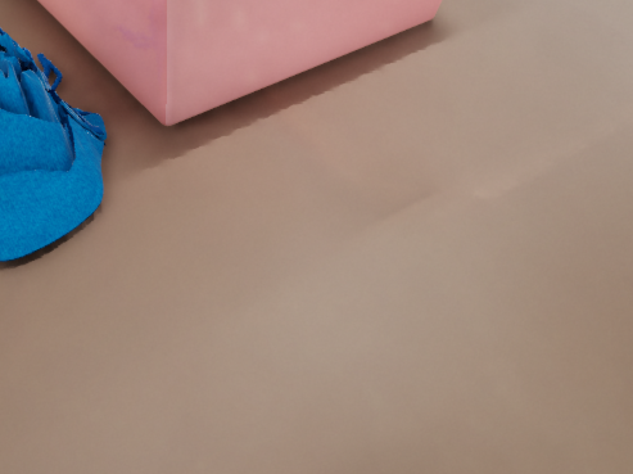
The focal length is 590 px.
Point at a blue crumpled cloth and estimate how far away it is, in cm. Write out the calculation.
Pixel: (16, 177)
Edges: (16, 259), (26, 48)
Size in pixels = √((26 − 16)² + (259 − 48)²) = 211 px
Physical size ≈ 12.5 cm
Distance from the camera = focal length × physical size ÷ size in pixels = 590 × 12.5 ÷ 211 = 35.0 cm
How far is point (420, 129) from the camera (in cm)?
44.5
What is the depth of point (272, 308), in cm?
32.2
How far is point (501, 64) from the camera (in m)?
0.521
